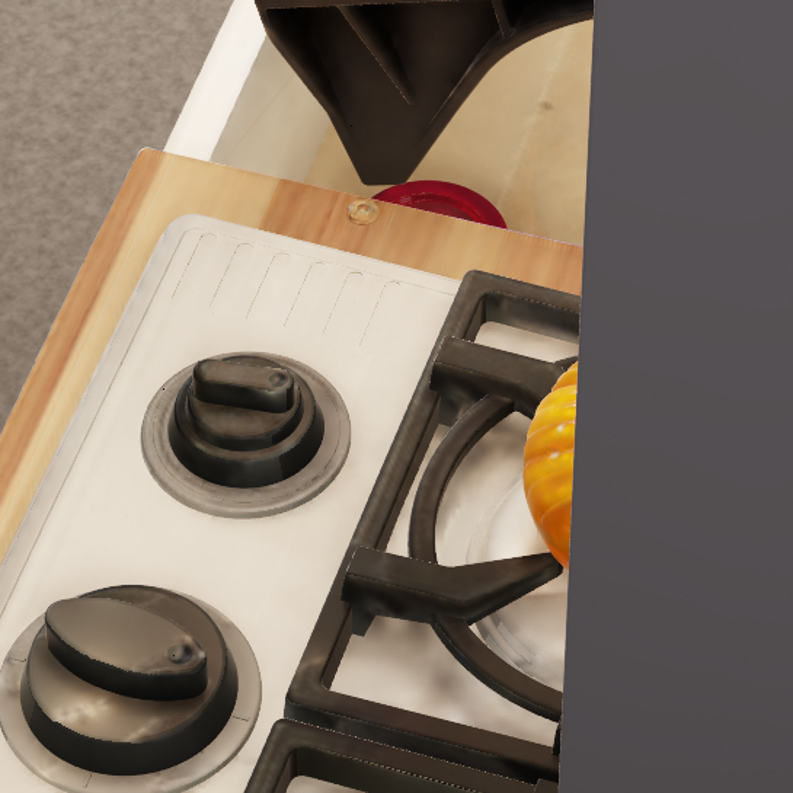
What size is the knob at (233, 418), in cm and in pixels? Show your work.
Real size ≈ 3.5 cm
Opposite edges: (176, 399), (319, 447)
Size in the image = sqrt((319 - 176)^2 + (447 - 399)^2) = 151 px
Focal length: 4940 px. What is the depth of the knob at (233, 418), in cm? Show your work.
Distance = focal length * real size / size in the image = 4940 * 3.5 / 151 = 114.5 cm
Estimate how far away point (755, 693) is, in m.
0.762
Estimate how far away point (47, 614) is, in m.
1.090
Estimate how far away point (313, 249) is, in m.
1.199
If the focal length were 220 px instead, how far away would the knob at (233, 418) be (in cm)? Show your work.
Distance = focal length * real size / size in the image = 220 * 3.5 / 151 = 5.1 cm
